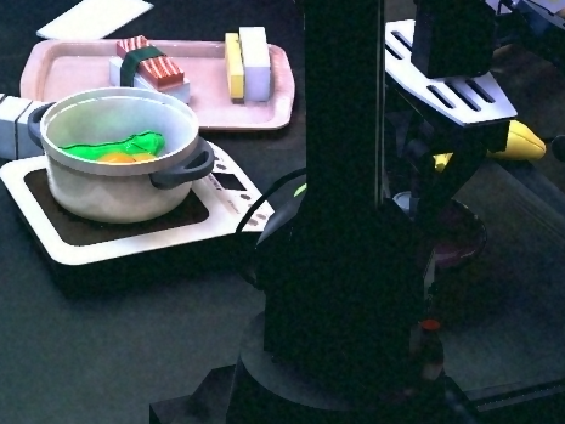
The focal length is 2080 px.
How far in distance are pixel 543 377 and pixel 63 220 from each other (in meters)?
0.37

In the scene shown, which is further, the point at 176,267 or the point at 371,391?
the point at 176,267

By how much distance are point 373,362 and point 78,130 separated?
42.6 centimetres

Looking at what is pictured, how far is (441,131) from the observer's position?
139.2 centimetres

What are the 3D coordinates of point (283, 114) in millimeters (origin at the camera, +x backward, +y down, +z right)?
(-1708, -80, 1)

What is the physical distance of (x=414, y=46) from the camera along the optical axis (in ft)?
4.66

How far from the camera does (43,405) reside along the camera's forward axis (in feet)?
4.54

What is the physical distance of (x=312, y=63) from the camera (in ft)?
3.66

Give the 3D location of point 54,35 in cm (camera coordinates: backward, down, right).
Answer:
(-183.1, -15.5, -20.1)

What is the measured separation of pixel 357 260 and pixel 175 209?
0.36 metres

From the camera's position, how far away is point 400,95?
145.5 centimetres

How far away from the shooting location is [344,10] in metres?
1.09

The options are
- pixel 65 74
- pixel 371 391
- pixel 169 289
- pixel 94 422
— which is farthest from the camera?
pixel 65 74

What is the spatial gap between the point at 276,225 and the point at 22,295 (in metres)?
0.35

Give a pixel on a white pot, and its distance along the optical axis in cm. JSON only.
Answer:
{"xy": [89, 120], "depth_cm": 157.2}

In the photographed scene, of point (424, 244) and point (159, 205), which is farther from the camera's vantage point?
point (159, 205)

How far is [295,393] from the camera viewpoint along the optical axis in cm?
121.3

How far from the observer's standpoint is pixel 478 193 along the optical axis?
1635 millimetres
